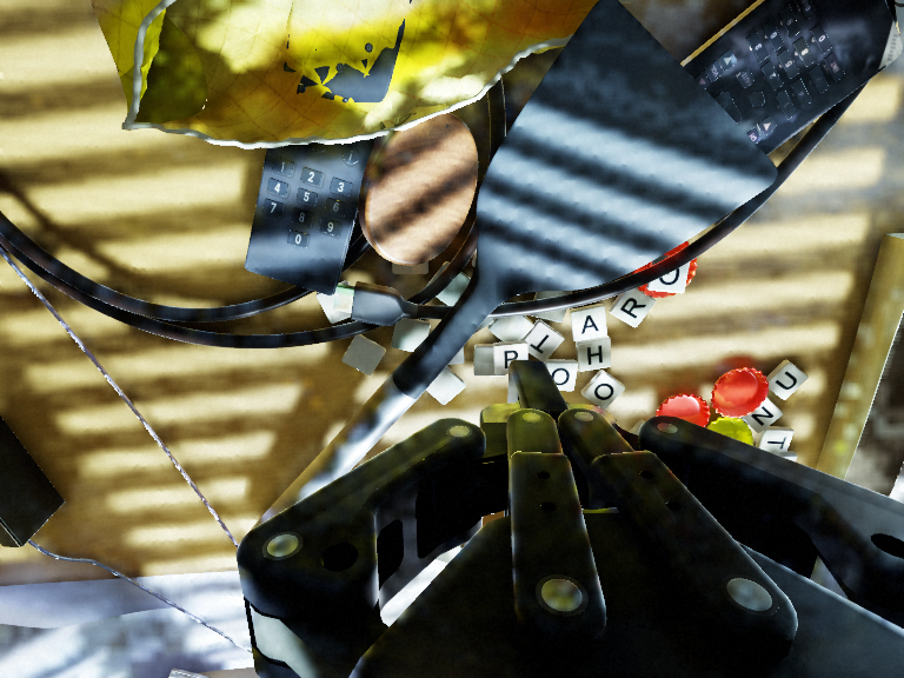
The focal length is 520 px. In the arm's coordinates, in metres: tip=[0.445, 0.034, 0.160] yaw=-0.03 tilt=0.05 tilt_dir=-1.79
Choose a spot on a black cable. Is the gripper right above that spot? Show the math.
Black cable: pixel (363, 299)
Spot straight below the gripper: (495, 297)
Error right in the picture ≈ -0.066 m
Error up in the picture ≈ 0.000 m
Picture right, in the arm's axes = (cos(yaw), sin(yaw)) = (cos(-0.03), sin(-0.03)) = (1.000, -0.030)
Picture up, in the arm's axes = (-sin(yaw), cos(yaw)) = (0.030, 1.000)
Move = error right * picture right + error up * picture up = -0.066 * (1.000, -0.030) + 0.000 * (0.030, 1.000) = (-0.066, 0.002) m
Goal = tip + move = (0.445, 0.034) + (-0.066, 0.002) = (0.379, 0.036) m
Distance to move = sqrt((-0.066)^2 + 0.002^2) = 0.066 m
Lined up (within 0.02 m)? 0.066 >= 0.02, so no
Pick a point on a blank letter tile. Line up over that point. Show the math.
Blank letter tile: pixel (486, 354)
Spot straight below the gripper: (495, 297)
Error right in the picture ≈ -0.002 m
Error up in the picture ≈ -0.039 m
Picture right, in the arm's axes = (cos(yaw), sin(yaw)) = (cos(-0.03), sin(-0.03)) = (1.000, -0.030)
Picture up, in the arm's axes = (-sin(yaw), cos(yaw)) = (0.030, 1.000)
Move = error right * picture right + error up * picture up = -0.002 * (1.000, -0.030) + (-0.039) * (0.030, 1.000) = (-0.003, -0.039) m
Goal = tip + move = (0.445, 0.034) + (-0.003, -0.039) = (0.442, -0.005) m
Distance to move = sqrt((-0.003)^2 + (-0.039)^2) = 0.039 m
Lined up before moving (within 0.02 m)? 0.039 >= 0.02, so no
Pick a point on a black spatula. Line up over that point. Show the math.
Black spatula: pixel (620, 138)
Spot straight below the gripper: (495, 297)
Error right in the picture ≈ 0.045 m
Error up in the picture ≈ 0.075 m
Picture right, in the arm's axes = (cos(yaw), sin(yaw)) = (cos(-0.03), sin(-0.03)) = (1.000, -0.030)
Picture up, in the arm's axes = (-sin(yaw), cos(yaw)) = (0.030, 1.000)
Move = error right * picture right + error up * picture up = 0.045 * (1.000, -0.030) + 0.075 * (0.030, 1.000) = (0.047, 0.074) m
Goal = tip + move = (0.445, 0.034) + (0.047, 0.074) = (0.492, 0.108) m
Distance to move = sqrt(0.047^2 + 0.074^2) = 0.088 m
Lined up before moving (within 0.02 m)? 0.088 >= 0.02, so no
